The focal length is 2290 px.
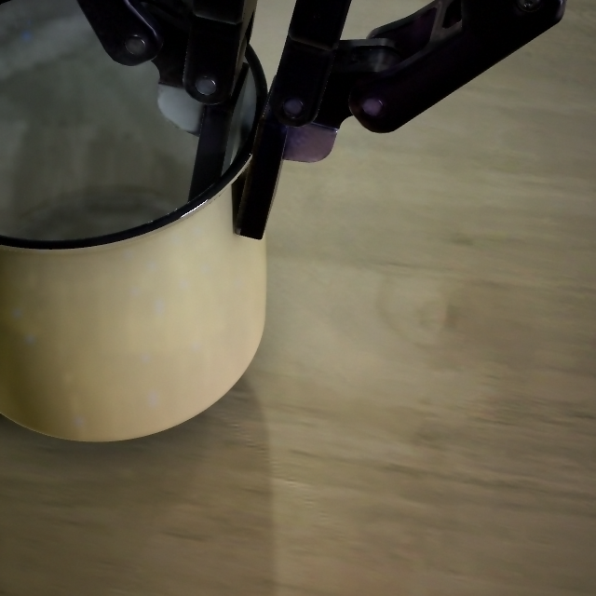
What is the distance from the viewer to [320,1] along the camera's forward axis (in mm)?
512

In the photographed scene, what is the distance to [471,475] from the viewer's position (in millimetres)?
609

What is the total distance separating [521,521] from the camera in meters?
0.599

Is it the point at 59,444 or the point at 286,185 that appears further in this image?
the point at 286,185

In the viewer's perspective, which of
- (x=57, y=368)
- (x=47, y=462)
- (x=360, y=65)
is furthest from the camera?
(x=47, y=462)

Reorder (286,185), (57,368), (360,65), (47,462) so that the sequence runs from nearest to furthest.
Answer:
(360,65), (57,368), (47,462), (286,185)

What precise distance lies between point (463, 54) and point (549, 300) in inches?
5.81

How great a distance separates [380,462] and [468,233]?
90mm

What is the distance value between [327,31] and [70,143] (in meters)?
0.134

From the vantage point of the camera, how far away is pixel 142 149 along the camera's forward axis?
0.631 m

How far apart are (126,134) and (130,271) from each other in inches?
3.43

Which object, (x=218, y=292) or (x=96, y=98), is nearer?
(x=218, y=292)

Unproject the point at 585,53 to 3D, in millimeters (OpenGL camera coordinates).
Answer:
(91, 77, -724)

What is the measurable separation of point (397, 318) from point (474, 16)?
0.498 feet

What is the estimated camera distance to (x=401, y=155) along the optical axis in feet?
2.273

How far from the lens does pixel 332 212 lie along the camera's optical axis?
676 millimetres

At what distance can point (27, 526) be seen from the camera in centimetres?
59.9

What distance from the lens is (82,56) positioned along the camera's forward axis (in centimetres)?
60.7

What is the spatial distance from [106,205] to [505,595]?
16.0 cm

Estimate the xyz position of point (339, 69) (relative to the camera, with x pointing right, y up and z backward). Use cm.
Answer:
(1.0, 5.4, -53.7)

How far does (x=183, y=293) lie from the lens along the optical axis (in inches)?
22.20

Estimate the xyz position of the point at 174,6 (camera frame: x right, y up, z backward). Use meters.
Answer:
(-0.029, 0.069, -0.542)

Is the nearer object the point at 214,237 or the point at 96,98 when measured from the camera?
the point at 214,237
